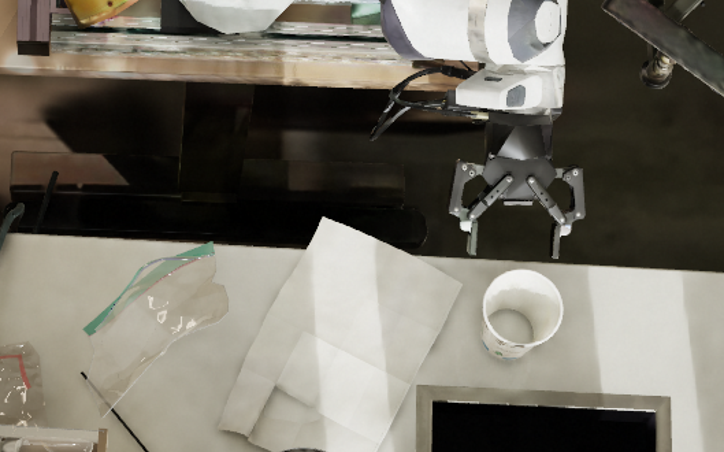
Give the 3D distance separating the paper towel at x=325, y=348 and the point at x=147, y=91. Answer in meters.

1.11 meters

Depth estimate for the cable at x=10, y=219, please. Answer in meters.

2.69 meters

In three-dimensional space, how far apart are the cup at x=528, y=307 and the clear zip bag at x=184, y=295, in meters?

0.39 meters

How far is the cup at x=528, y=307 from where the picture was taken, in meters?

2.69 meters

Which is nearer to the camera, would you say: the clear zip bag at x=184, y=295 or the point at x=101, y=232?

The clear zip bag at x=184, y=295

